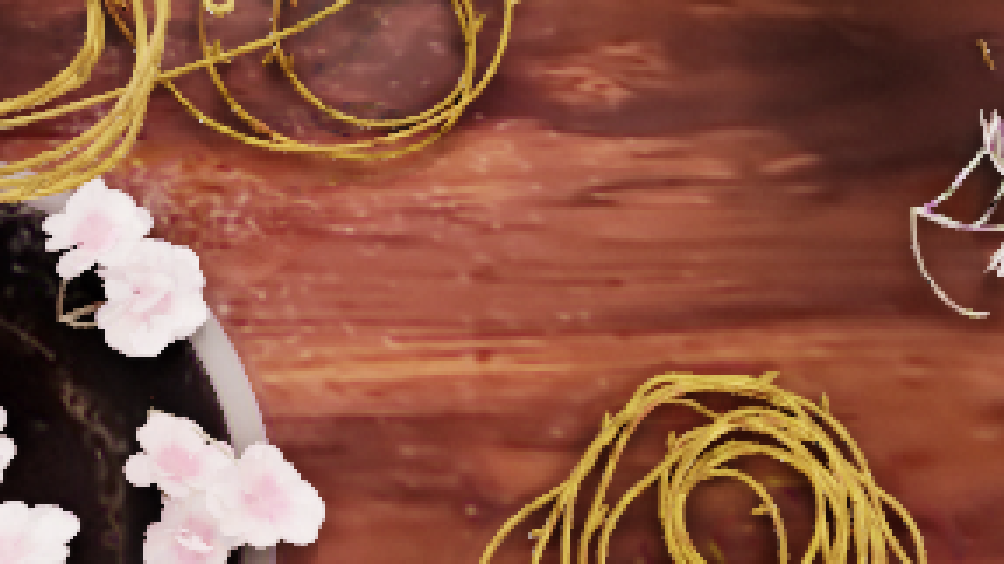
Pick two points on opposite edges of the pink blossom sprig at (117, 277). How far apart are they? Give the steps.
Actual size ≈ 7.1 cm
Edge pixels: (49, 219), (184, 335)
Apparent size = √((184 − 49)² + (335 − 219)²) = 178 px
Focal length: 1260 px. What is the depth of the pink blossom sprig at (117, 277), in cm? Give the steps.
Distance = focal length × actual size / apparent size = 1260 × 7.1 / 178 = 50.3 cm
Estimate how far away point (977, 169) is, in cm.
57.7
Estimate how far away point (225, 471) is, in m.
0.508
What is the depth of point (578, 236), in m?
0.551
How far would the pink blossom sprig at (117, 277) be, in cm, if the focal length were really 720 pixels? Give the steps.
Distance = focal length × actual size / apparent size = 720 × 7.1 / 178 = 28.7 cm
